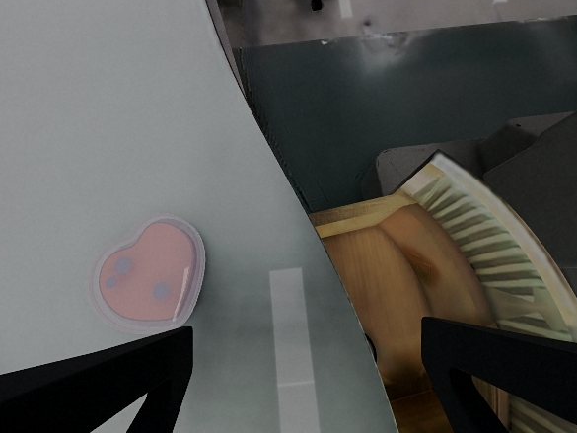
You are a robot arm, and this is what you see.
How do I reposition the tool tip sideways and up or down so it's aimed at the pink heart-shaped container at [146, 267]? Answer in a sentence.
Answer: Shift 7.2 cm left and 1.0 cm up.
Is the gripper going to be short of the pink heart-shaped container at [146, 267] even after moving 2 cm in the direction it points? (yes/no)
Answer: yes
Where does point [485, 270] sit laterally compared with the fingertips? Tell me briefly.
Answer: Looks like 17.5 cm right.
Does point [442, 251] sit on the left-hand side of the gripper in this picture? (yes/no)
Answer: no
How far must I push the gripper forward so the fingertips line up with point [485, 270]? Tell me briefly.
Answer: About 16.4 cm.
